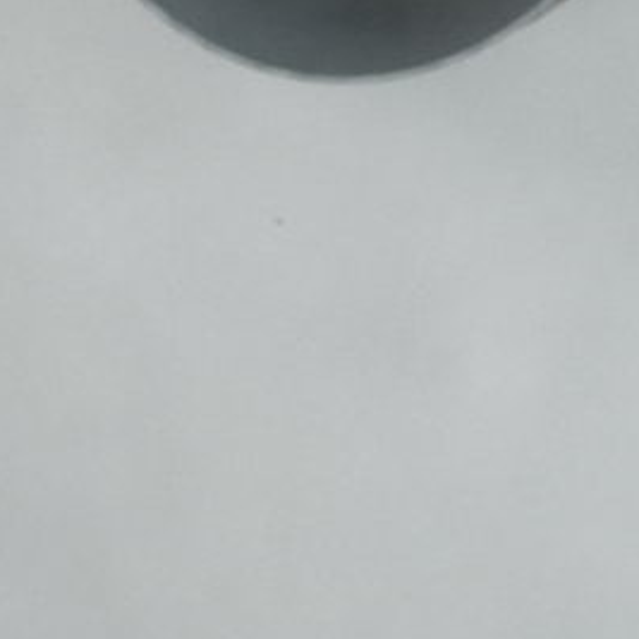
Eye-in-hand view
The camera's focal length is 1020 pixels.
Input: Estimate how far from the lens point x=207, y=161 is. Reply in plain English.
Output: The z-distance from the camera to point x=207, y=161 is 409 mm.
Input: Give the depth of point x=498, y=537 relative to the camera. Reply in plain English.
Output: The depth of point x=498, y=537 is 460 mm.
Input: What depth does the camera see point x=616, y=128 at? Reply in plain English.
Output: The z-distance from the camera to point x=616, y=128 is 394 mm.
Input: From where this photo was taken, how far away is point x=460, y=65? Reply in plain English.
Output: The depth at point x=460, y=65 is 390 mm.
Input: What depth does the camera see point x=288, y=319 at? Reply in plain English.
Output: From the lens, point x=288, y=319 is about 430 mm away.
